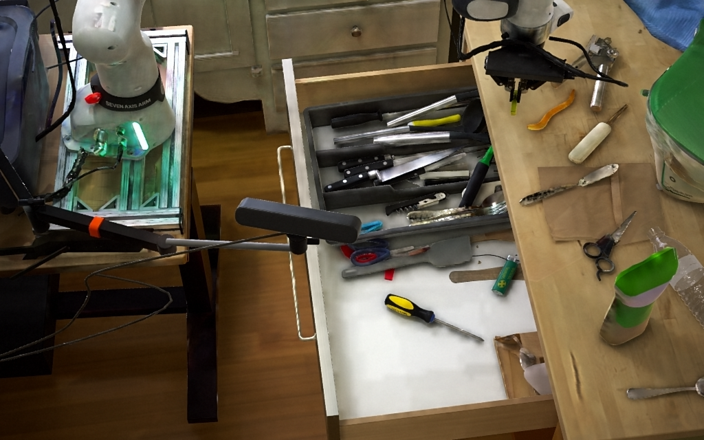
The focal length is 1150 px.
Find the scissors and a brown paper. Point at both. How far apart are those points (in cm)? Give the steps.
Scissors: at (610, 240), depth ~ 202.4 cm
Brown paper: at (569, 209), depth ~ 206.9 cm
Difference in the image plane ~ 8.3 cm
Depth difference = 206.9 - 202.4 = 4.5 cm
Straight-line distance = sqrt(difference in the image plane**2 + depth difference**2) = sqrt(8.3**2 + 4.5**2) = 9.4 cm
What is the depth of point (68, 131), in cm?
227.1
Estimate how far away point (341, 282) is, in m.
2.214
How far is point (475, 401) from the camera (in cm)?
206.7
